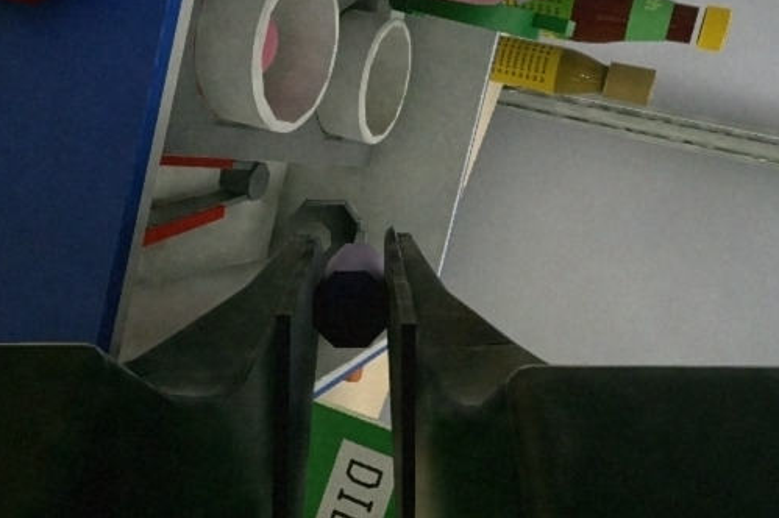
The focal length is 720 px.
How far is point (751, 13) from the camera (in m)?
0.646
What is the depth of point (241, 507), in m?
0.076
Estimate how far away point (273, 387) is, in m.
0.098
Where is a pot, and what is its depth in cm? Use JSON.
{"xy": [248, 8], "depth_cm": 17.9}
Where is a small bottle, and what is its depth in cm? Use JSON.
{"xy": [525, 74], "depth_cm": 59.6}
